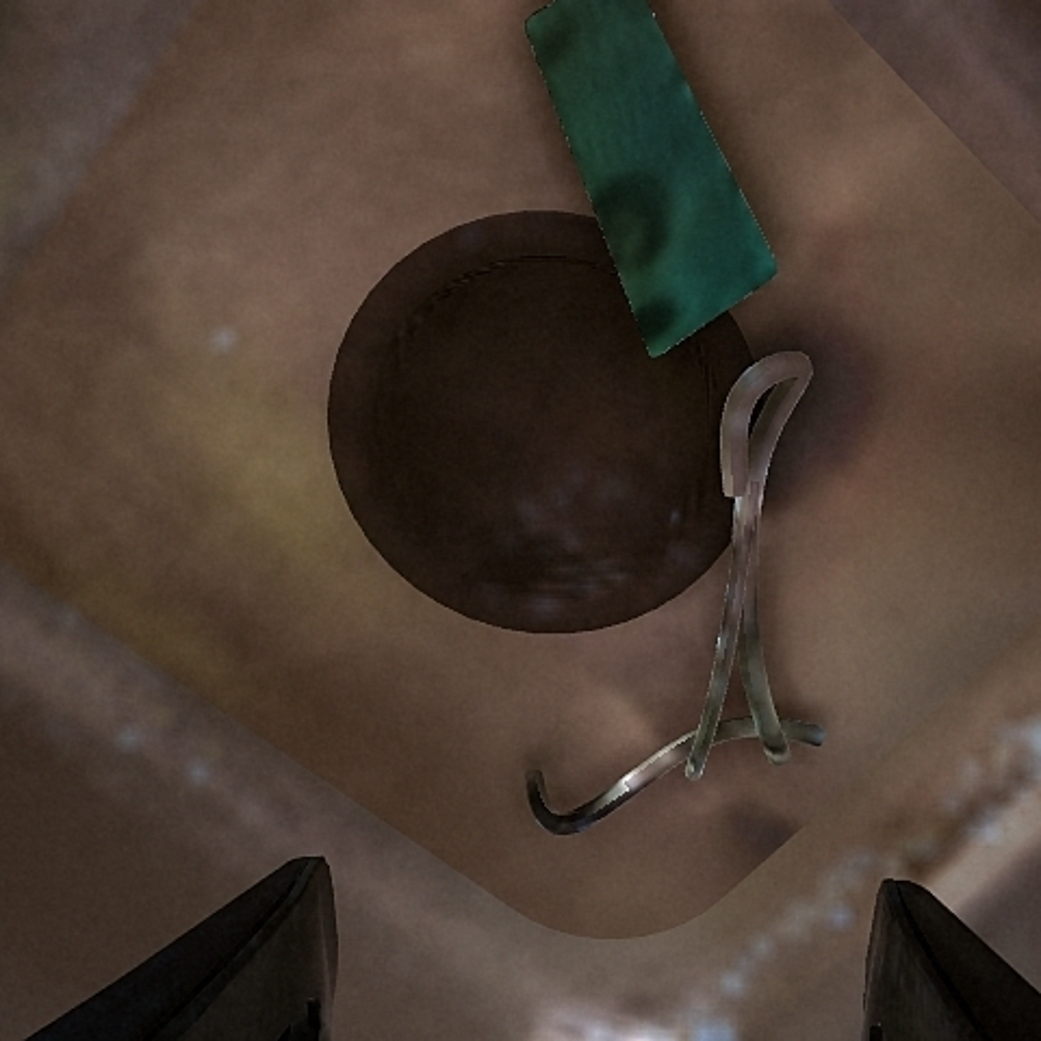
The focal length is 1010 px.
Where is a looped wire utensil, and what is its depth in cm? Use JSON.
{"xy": [755, 452], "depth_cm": 22.7}
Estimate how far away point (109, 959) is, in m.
0.220
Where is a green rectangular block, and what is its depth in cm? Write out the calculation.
Position in the image: (677, 285)
Opposite edges: (585, 186), (713, 137)
Span in pixels = √((713 − 585)² + (186 − 137)²) = 137 px
Physical span ≈ 2.7 cm
Depth = focal length × physical span / span in pixels = 1010 × 2.7 / 137 = 19.9 cm
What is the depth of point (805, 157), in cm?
21.3
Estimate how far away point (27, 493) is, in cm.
23.7
